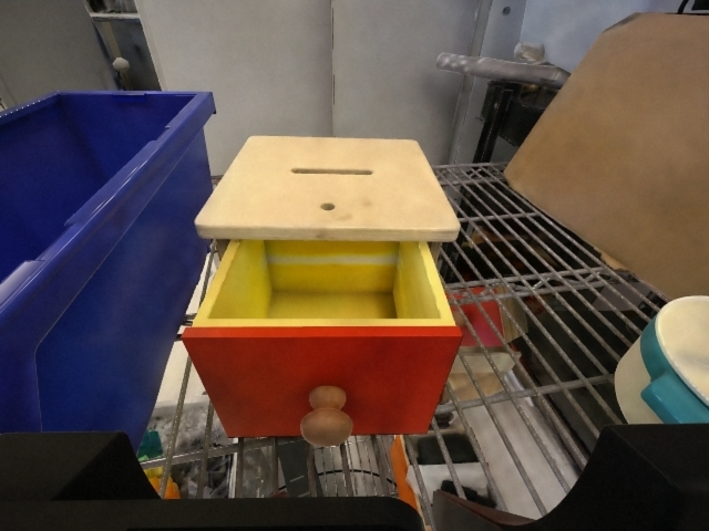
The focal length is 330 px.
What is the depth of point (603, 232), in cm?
36.5
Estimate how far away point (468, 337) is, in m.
0.523
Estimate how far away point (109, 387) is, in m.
0.158
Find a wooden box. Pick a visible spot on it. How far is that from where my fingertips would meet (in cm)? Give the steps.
Where the fingertips would meet: at (360, 500), depth: about 13.5 cm
Wooden box: at (305, 351), depth: about 14.1 cm
Forward = object depth - fingertip depth = 14.1 - 13.5 = 0.6 cm
Right of the fingertips: about -2.4 cm
Down from the fingertips: about -6.0 cm
Straight-line distance = sqrt(forward^2 + right^2 + down^2) = sqrt(0.6^2 + (-2.4)^2 + (-6.0)^2) = 6.5 cm
